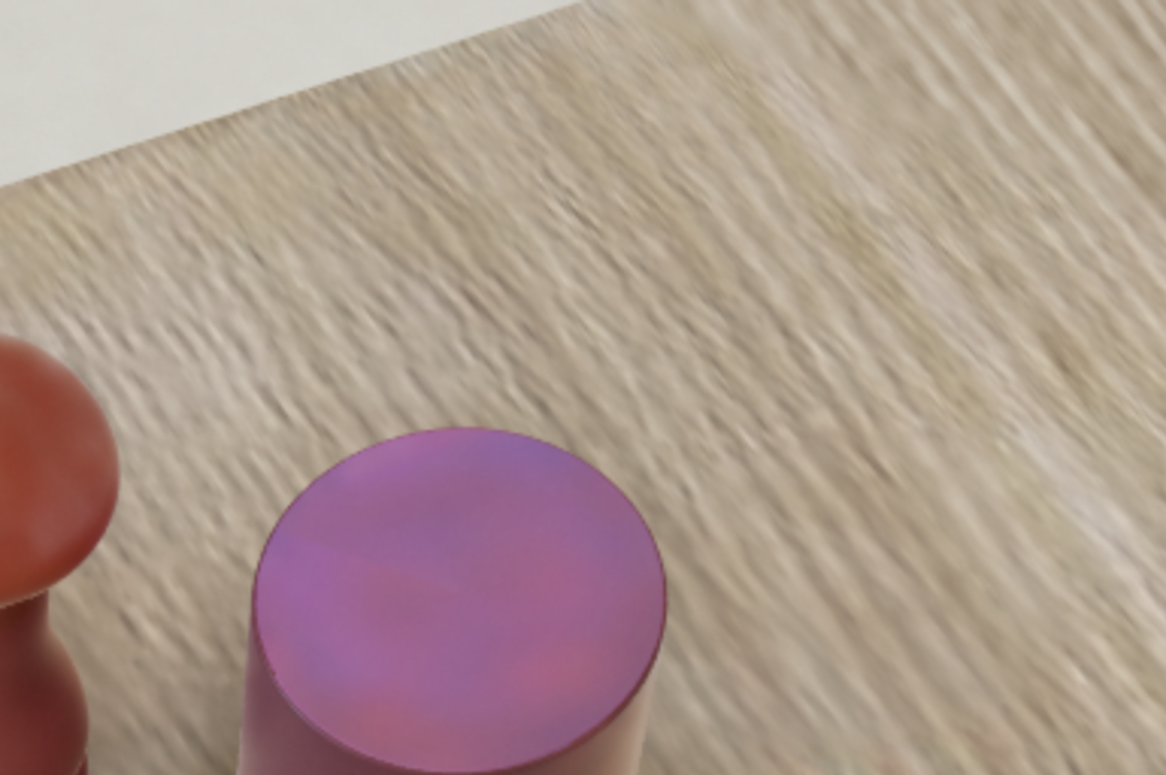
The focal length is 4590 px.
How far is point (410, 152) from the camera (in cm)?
50.2
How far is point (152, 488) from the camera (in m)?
0.470
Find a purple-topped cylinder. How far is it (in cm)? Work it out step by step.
Location: (428, 697)
Opposite edges: (245, 680), (638, 758)
Apparent size = √((638 - 245)² + (758 - 680)²) = 401 px
Physical size ≈ 3.7 cm
Distance from the camera = focal length · physical size / apparent size = 4590 · 3.7 / 401 = 42.4 cm
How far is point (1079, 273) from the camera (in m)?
0.502
